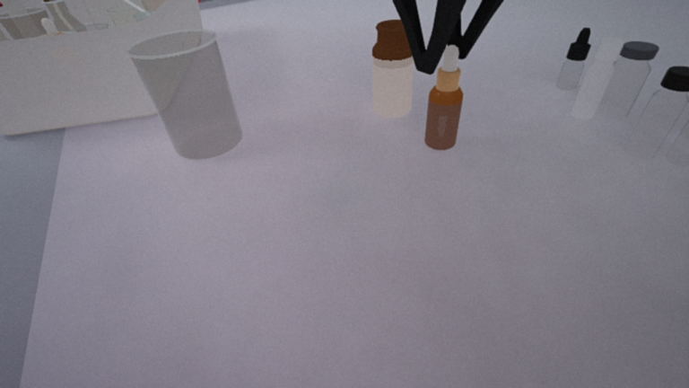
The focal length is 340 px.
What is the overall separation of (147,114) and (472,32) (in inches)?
14.10

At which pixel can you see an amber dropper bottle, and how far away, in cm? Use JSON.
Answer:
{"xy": [445, 93], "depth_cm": 27.4}

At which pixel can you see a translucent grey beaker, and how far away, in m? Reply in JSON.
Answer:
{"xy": [193, 66], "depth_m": 0.271}

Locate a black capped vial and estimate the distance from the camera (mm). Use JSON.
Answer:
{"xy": [656, 124], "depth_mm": 257}

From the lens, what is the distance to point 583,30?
34.3 cm

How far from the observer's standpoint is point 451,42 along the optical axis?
268 millimetres

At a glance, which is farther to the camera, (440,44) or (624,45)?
(624,45)

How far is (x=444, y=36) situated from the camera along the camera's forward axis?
219mm

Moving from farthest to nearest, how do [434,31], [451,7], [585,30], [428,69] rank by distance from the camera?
1. [585,30]
2. [428,69]
3. [434,31]
4. [451,7]

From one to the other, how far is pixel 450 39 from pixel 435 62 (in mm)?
46

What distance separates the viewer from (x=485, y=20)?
0.790 ft

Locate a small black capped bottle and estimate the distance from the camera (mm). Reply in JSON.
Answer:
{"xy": [571, 71], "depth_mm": 362}

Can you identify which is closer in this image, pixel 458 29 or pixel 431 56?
pixel 431 56

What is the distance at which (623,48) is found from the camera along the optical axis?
0.30m

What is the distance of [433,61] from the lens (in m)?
0.24

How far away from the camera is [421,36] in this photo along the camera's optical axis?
0.24m

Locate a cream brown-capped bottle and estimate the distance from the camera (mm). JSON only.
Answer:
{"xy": [396, 90], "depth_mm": 335}

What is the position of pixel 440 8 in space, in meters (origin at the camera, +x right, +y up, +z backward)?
(0.058, 0.111, -0.205)

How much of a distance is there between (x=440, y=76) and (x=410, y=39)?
4.3cm

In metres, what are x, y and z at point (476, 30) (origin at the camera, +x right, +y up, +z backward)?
(0.096, 0.118, -0.248)

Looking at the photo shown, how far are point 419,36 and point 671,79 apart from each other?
0.18 metres

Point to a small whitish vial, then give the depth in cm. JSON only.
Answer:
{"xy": [592, 100], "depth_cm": 31.4}

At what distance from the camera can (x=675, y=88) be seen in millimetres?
240
